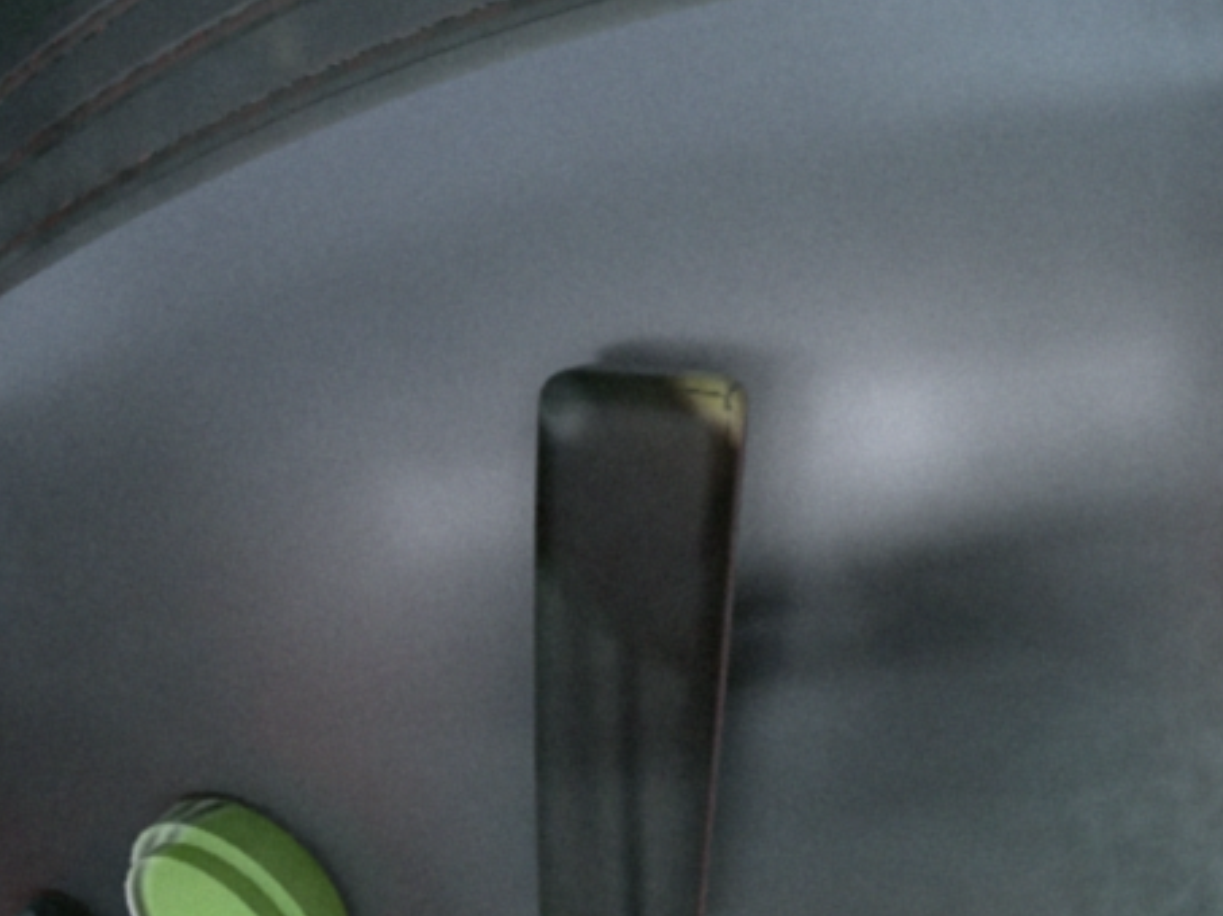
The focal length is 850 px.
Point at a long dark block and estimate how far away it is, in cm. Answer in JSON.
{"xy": [603, 820], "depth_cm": 18.8}
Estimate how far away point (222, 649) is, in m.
0.229
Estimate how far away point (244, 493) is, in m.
0.215
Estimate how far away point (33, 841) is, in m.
0.277
